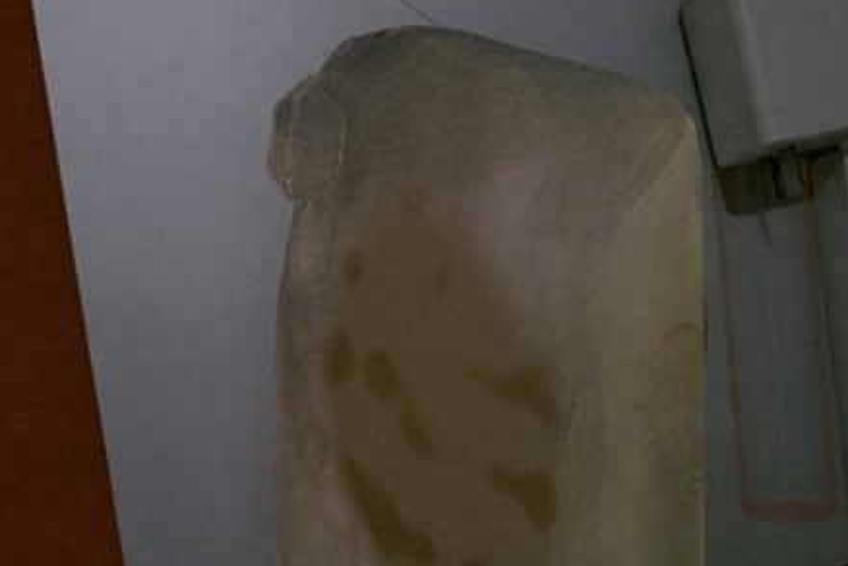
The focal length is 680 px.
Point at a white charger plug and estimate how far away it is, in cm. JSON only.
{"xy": [763, 76], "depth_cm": 20.2}
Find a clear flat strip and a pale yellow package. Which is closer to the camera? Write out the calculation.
Clear flat strip: pixel (765, 421), depth ~ 20.3 cm
Pale yellow package: pixel (483, 338), depth ~ 11.9 cm
Comparison: 11.9 < 20.3
Closer to the camera: pale yellow package
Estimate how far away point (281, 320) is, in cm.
13.5
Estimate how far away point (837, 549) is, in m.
0.236
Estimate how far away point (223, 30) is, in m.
0.179
